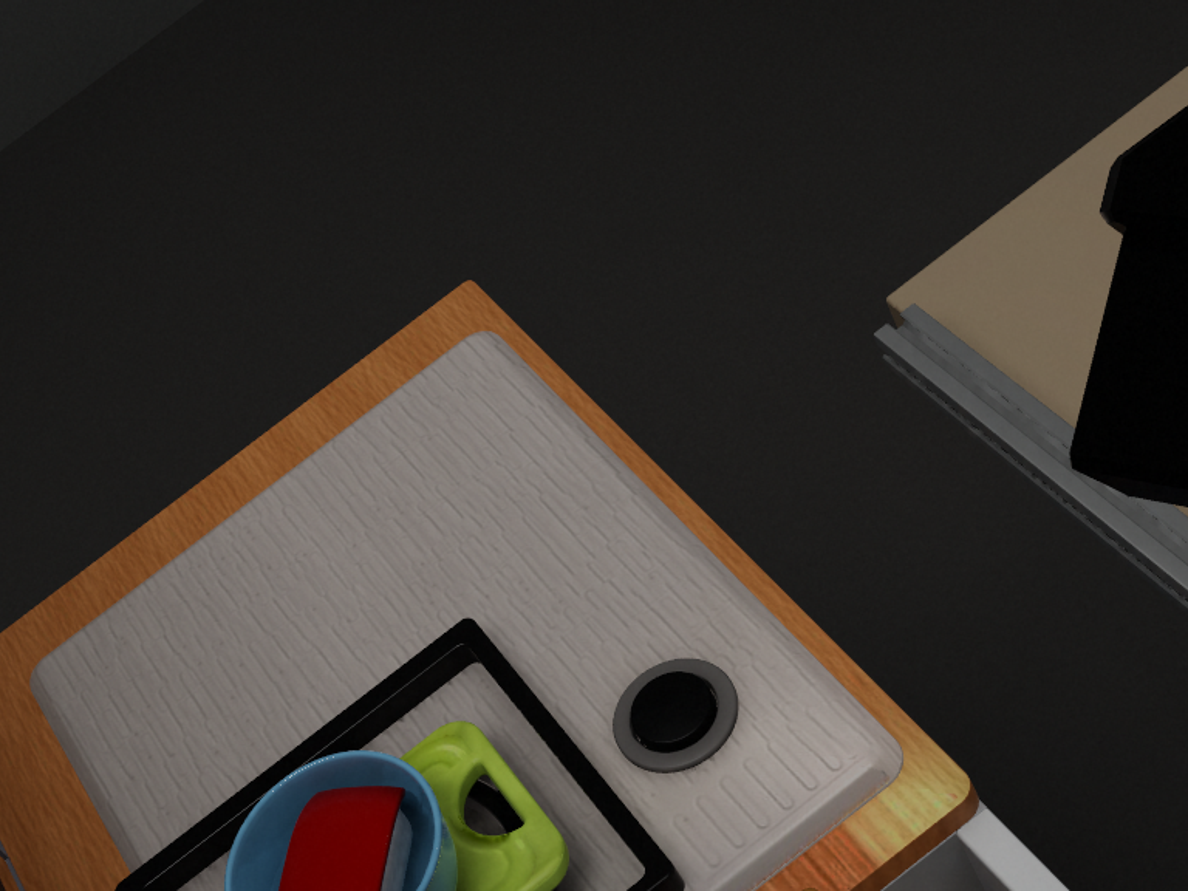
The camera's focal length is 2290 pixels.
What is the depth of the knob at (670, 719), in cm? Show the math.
Physical size ≈ 4.4 cm
Edge pixels: (629, 761), (721, 669)
Size in the image = √((721 − 629)² + (761 − 669)²) = 130 px
Depth = focal length × physical size ÷ size in the image = 2290 × 4.4 ÷ 130 = 77.5 cm
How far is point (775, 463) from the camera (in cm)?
182.5
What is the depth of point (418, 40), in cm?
238.0
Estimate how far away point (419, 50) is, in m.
2.37
